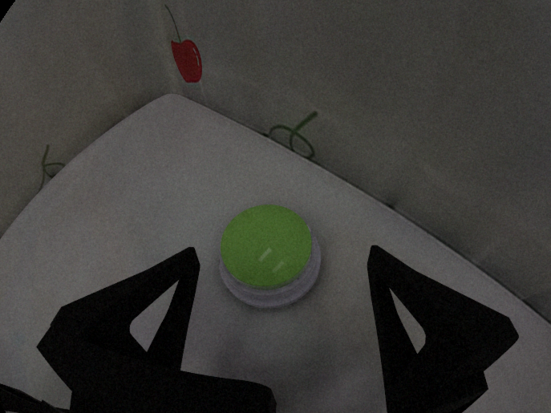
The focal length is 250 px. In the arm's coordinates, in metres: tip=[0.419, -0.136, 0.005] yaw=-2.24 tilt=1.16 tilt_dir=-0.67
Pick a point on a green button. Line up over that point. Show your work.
Green button: at (284, 266)
Going straight down, the gripper lands at: (286, 296)
Offset right in the picture ≈ 0.000 m
Offset up in the picture ≈ 0.015 m
Picture right, in the arm's axes = (cos(yaw), sin(yaw)) = (cos(-2.24), sin(-2.24)) = (-0.620, -0.784)
Picture up, in the arm's axes = (-sin(yaw), cos(yaw)) = (0.784, -0.620)
Move = offset right × picture right + offset up × picture up = 0.000 × (-0.620, -0.784) + 0.015 × (0.784, -0.620) = (0.012, -0.009) m
Goal = tip + move = (0.419, -0.136) + (0.012, -0.009) = (0.431, -0.145) m
Distance to move = √(0.012² + (-0.009)²) = 0.015 m
Lined up already (within 0.02 m)? 0.015 < 0.02, so yes
